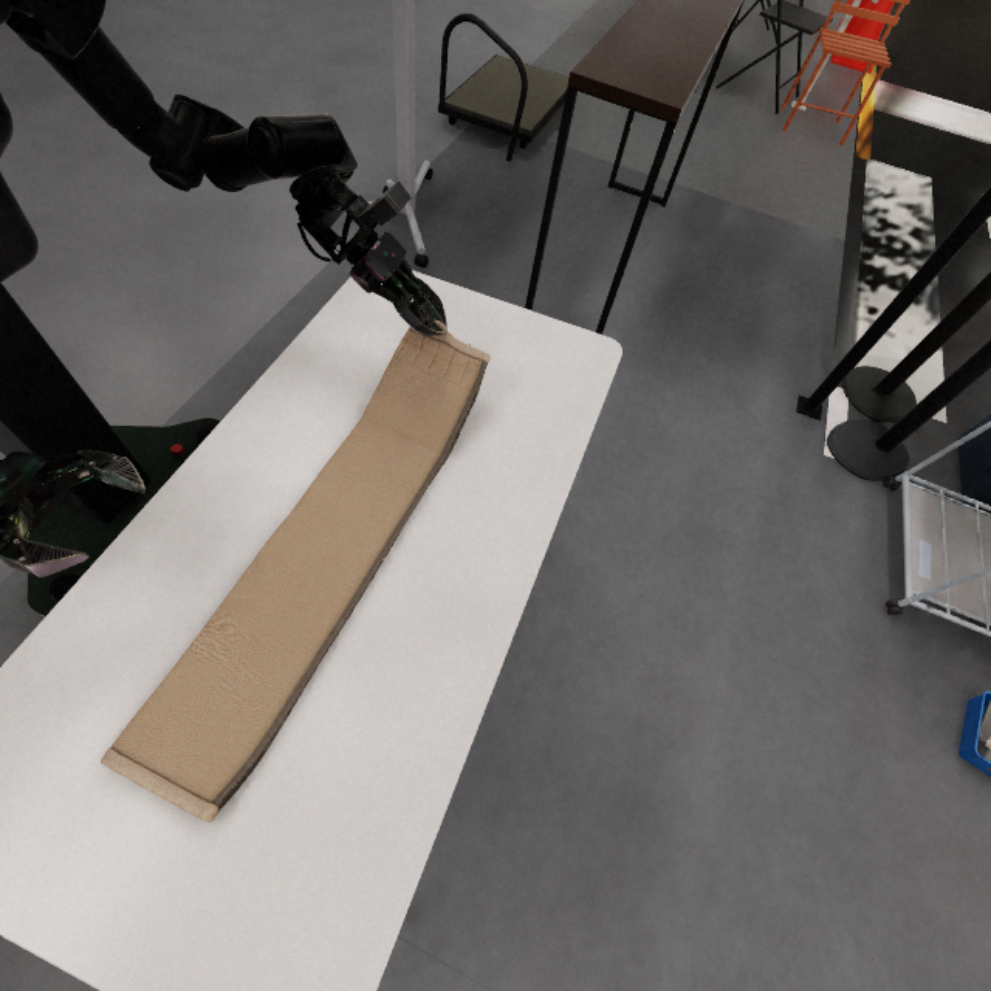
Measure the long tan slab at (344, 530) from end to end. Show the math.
True span ≈ 78.7 cm
Edges: (156, 794), (475, 347)
Span in the image = √((475 - 156)² + (794 - 347)²) = 549 px
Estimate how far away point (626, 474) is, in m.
1.991
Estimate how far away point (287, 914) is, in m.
0.615
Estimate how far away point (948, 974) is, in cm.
131.3
